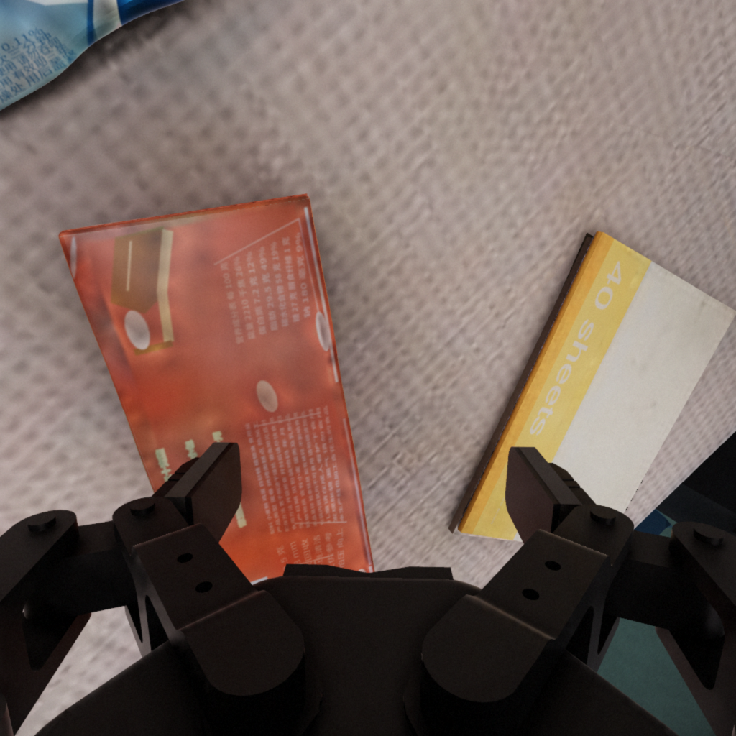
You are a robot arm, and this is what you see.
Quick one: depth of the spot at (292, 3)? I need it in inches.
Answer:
7.6 in or so.
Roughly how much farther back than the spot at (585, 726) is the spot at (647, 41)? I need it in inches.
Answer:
7.9 in.
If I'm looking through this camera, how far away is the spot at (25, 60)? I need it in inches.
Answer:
6.3 in.
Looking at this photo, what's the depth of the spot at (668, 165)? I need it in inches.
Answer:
The spot at (668, 165) sits about 11.4 in away.
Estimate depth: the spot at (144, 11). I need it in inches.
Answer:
It's about 6.5 in away.
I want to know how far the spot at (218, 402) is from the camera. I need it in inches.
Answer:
7.2 in from the camera.
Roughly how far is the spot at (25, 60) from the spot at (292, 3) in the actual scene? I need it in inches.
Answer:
~4.1 in
